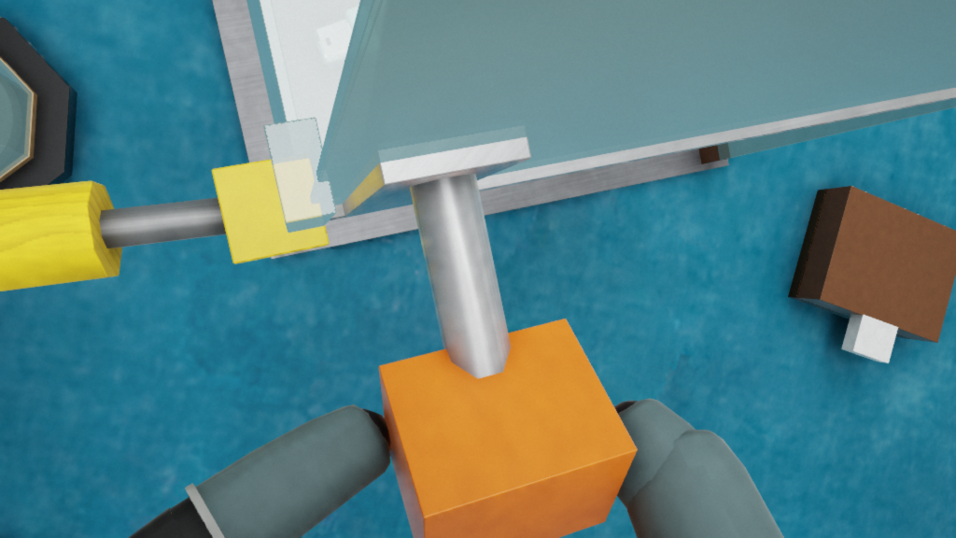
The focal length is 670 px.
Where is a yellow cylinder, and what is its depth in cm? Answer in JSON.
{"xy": [72, 243], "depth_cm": 13.3}
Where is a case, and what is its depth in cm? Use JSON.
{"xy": [870, 252], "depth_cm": 43.5}
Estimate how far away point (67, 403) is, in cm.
34.2
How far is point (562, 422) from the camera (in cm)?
9.9
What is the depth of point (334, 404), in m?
0.38
